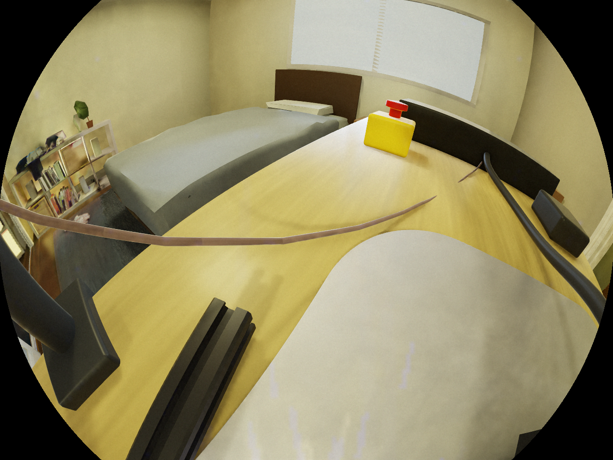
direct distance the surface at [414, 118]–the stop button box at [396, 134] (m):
0.17
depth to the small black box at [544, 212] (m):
0.22
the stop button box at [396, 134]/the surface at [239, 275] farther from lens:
stop button box at [396, 134]
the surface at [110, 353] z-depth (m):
0.07
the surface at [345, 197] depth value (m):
0.21
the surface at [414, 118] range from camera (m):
0.40
